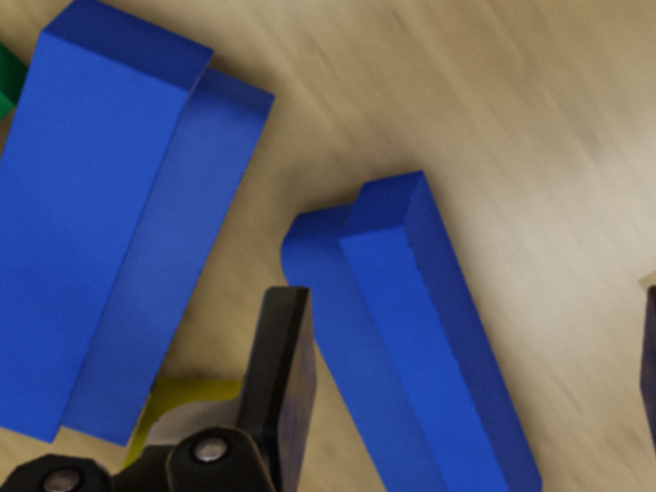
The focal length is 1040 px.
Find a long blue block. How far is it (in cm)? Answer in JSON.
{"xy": [380, 243], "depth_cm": 28.1}
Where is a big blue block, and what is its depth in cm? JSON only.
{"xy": [107, 226], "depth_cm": 27.9}
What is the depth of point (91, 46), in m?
0.260
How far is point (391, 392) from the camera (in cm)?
30.8
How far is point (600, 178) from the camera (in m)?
0.310
